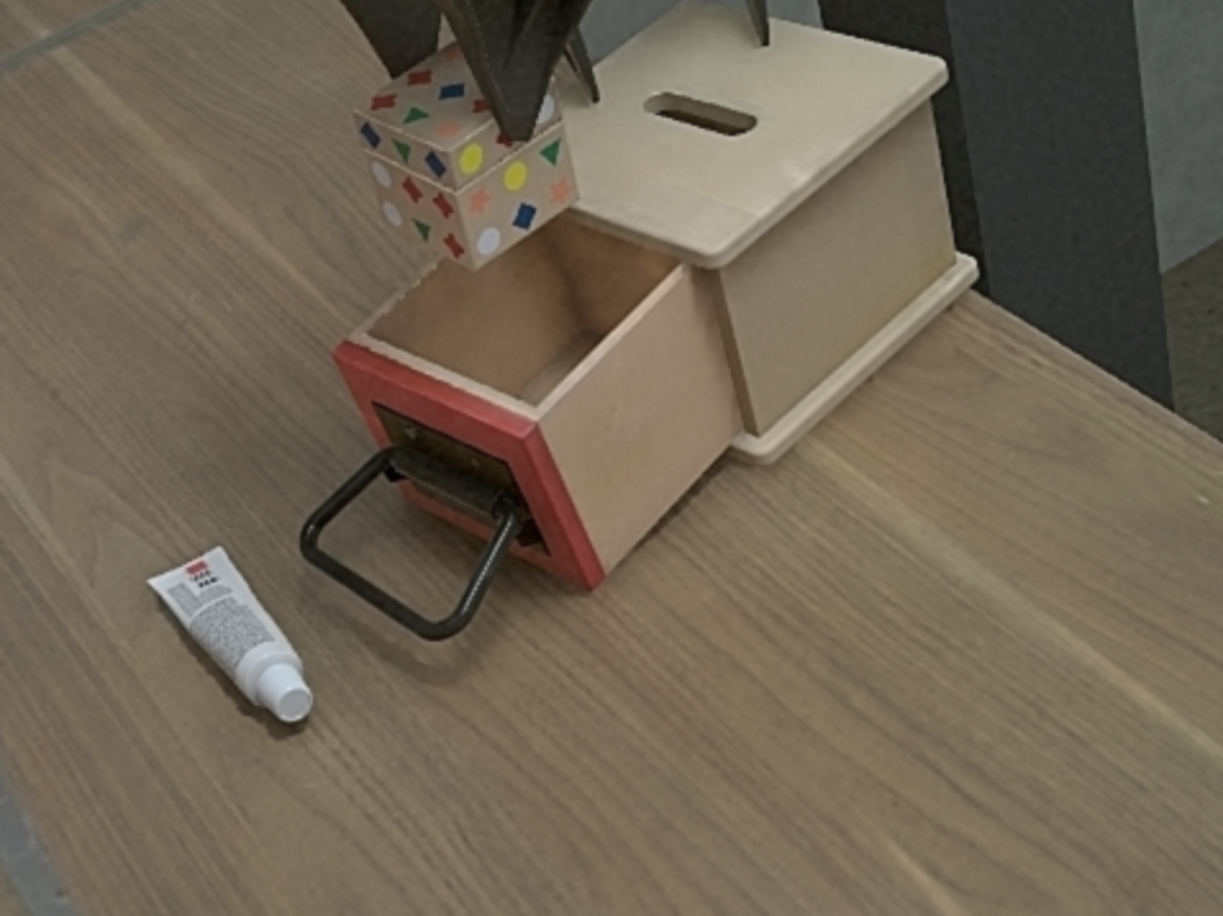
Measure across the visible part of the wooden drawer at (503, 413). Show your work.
Physical size ≈ 14.2 cm
Opposite edges: (386, 303), (637, 539)
Size in the image = sqrt((637 - 386)^2 + (539 - 303)^2) = 345 px
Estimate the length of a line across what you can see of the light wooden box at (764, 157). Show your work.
Physical size ≈ 18.8 cm
Opposite edges: (664, 13), (899, 351)
Size in the image = sqrt((899 - 664)^2 + (351 - 13)^2) = 412 px
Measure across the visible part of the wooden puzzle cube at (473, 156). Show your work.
Physical size ≈ 7.7 cm
Opposite edges: (415, 66), (525, 235)
Size in the image = sqrt((525 - 415)^2 + (235 - 66)^2) = 202 px
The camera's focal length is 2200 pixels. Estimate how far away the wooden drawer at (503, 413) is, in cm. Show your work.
Depth = focal length * physical size / size in the image = 2200 * 14.2 / 345 = 90.6 cm
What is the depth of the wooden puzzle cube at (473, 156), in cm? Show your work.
Depth = focal length * physical size / size in the image = 2200 * 7.7 / 202 = 83.9 cm
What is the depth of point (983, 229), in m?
1.409
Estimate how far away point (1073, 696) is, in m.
0.766
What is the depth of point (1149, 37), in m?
2.183
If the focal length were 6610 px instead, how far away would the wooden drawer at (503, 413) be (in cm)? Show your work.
Depth = focal length * physical size / size in the image = 6610 * 14.2 / 345 = 272.1 cm
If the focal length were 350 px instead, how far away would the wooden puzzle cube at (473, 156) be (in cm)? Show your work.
Depth = focal length * physical size / size in the image = 350 * 7.7 / 202 = 13.3 cm
